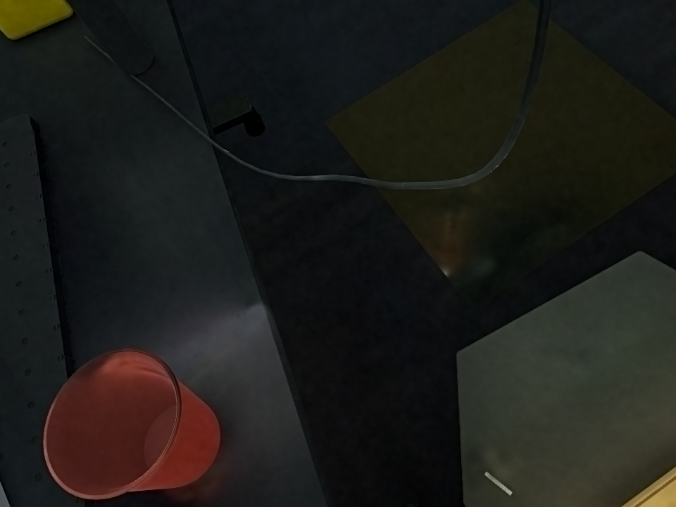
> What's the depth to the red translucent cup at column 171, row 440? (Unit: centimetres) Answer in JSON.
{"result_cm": 30.7}
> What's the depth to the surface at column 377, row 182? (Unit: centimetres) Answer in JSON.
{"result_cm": 24.1}
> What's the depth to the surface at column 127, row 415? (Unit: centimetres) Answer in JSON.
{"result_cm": 37.9}
